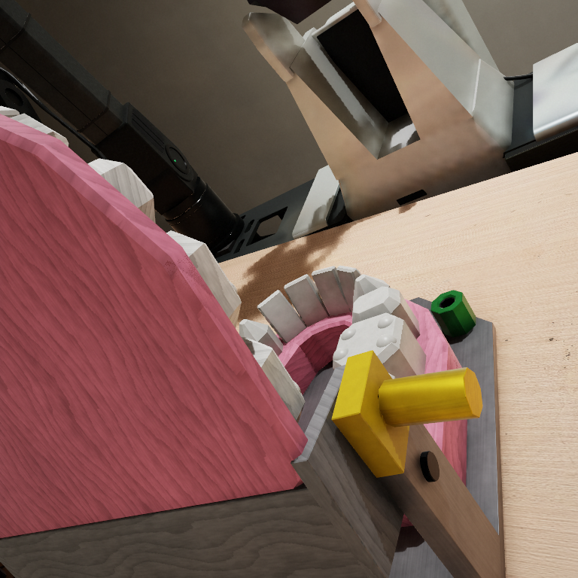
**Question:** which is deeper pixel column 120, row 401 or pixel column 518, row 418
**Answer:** pixel column 518, row 418

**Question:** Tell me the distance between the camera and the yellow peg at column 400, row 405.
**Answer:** 6.8 inches

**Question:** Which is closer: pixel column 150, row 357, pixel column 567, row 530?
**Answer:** pixel column 150, row 357

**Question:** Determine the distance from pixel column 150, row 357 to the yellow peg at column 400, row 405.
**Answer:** 3.0 inches

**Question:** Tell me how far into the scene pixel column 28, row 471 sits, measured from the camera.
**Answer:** 8.3 inches

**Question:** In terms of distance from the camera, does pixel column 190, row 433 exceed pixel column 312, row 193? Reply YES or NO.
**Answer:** NO

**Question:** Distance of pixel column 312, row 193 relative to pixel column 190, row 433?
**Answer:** 23.7 inches

